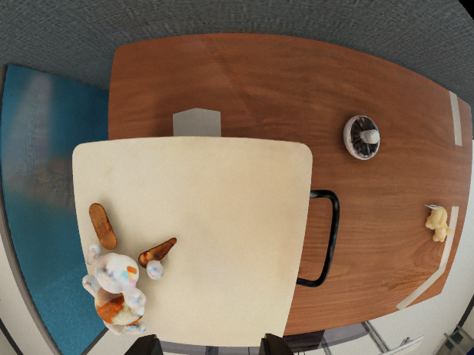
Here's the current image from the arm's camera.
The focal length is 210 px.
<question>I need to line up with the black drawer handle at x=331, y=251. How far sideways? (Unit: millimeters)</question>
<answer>right: 111 millimeters</answer>
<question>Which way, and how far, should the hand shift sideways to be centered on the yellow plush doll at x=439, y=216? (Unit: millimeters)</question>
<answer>right: 319 millimeters</answer>
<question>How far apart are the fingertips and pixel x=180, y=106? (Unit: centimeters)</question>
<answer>20.8 centimeters</answer>
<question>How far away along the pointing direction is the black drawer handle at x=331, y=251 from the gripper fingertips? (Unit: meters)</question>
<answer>0.098 meters</answer>
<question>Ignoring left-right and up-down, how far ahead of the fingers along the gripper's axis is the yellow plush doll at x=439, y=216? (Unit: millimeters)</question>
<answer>113 millimeters</answer>
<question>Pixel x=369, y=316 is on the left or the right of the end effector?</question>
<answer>right</answer>
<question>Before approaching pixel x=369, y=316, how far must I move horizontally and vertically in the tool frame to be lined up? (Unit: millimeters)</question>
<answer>right: 250 millimeters, then down: 153 millimeters</answer>
